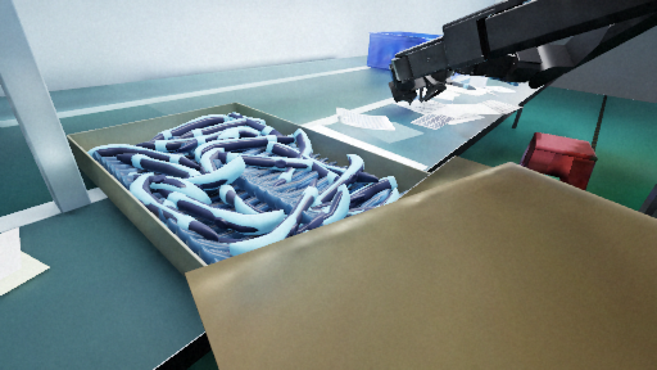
- For this image, determine the depth of the white frame sticker sheet at (434, 104).
- 1096 millimetres
- Tell which is farther away: the spot at pixel (425, 256) or the spot at pixel (486, 199).
- the spot at pixel (486, 199)
- From where this photo was taken, how far away is the spot at pixel (495, 279)?
- 259 millimetres
- How far does the spot at pixel (135, 305) lie from the point of view of this shot?
- 325 millimetres
